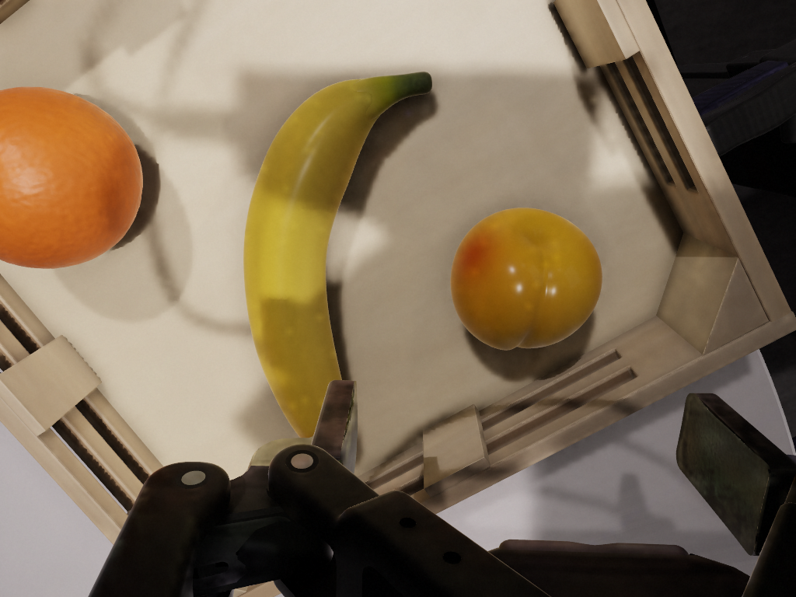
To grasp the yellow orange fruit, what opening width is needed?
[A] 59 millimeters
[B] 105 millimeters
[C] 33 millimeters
[A]
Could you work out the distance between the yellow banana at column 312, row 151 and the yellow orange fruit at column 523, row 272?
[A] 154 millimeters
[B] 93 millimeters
[B]
